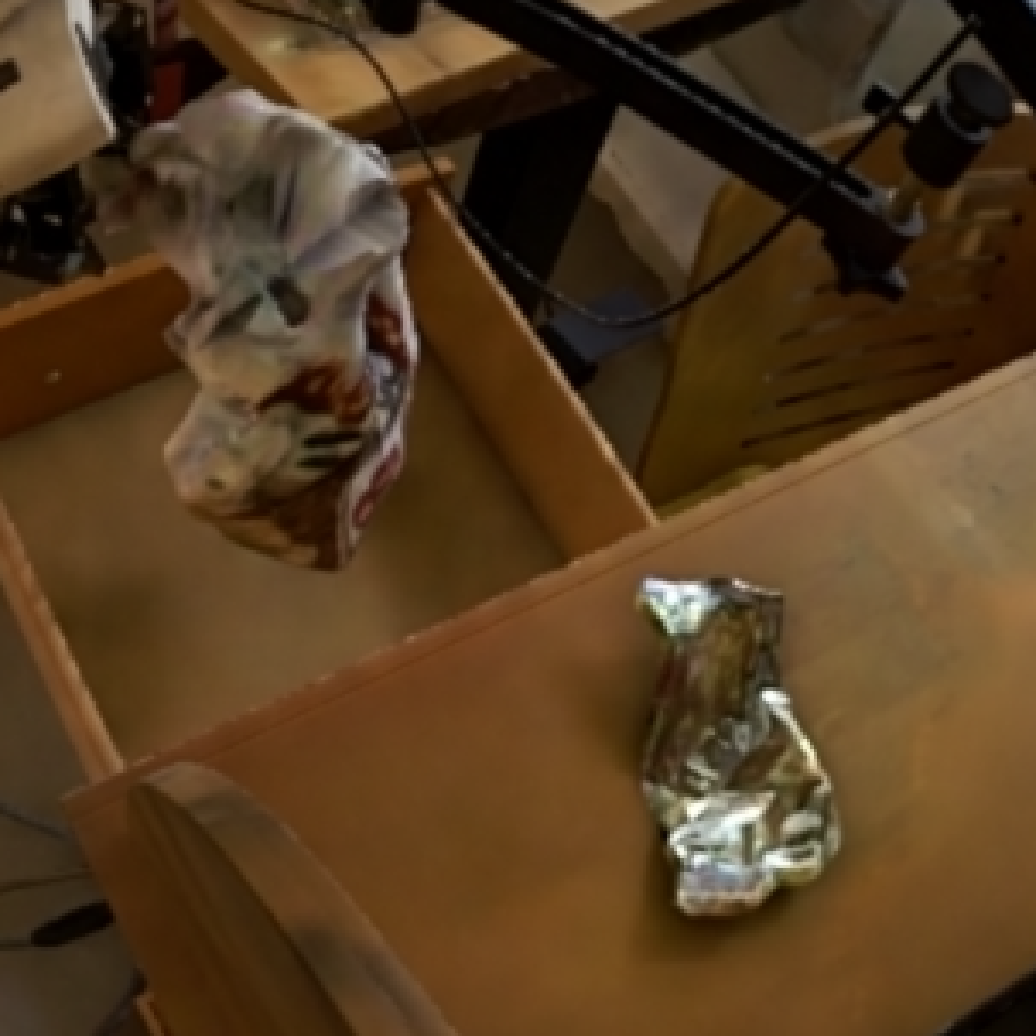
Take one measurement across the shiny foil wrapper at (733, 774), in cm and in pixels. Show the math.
Physical size ≈ 15.3 cm
Edge pixels: (689, 584), (763, 898)
Apparent size = √((763 − 689)² + (898 − 584)²) = 323 px
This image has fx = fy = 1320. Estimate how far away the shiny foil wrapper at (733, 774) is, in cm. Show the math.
Distance = focal length × physical size / apparent size = 1320 × 15.3 / 323 = 62.5 cm
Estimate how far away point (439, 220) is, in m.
0.788
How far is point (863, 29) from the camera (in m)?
1.118
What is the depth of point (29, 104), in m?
0.397
